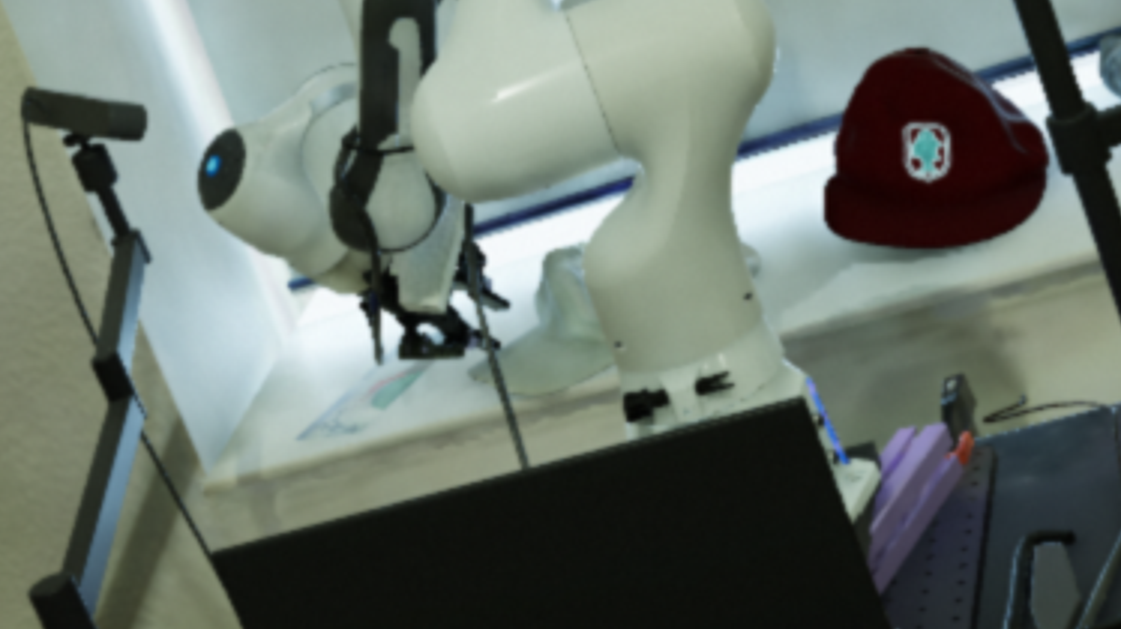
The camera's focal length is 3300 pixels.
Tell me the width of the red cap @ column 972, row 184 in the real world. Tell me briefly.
The width across the red cap @ column 972, row 184 works out to 0.18 meters.
